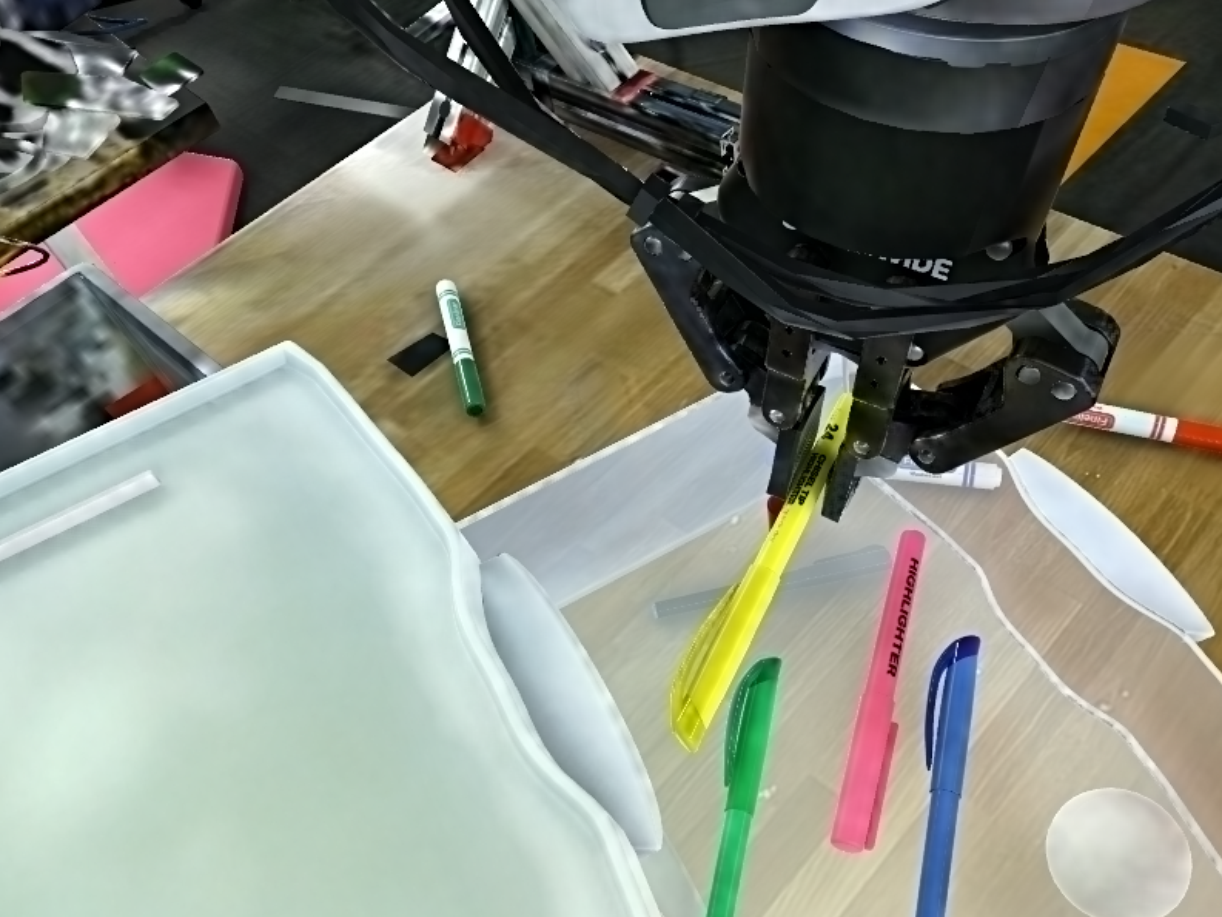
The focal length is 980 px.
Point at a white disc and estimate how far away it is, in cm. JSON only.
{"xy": [1111, 882], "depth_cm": 29.1}
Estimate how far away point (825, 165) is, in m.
0.20
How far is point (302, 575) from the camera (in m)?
0.24
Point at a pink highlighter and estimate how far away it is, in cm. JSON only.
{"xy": [872, 774], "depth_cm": 34.4}
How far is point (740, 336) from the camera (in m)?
0.30
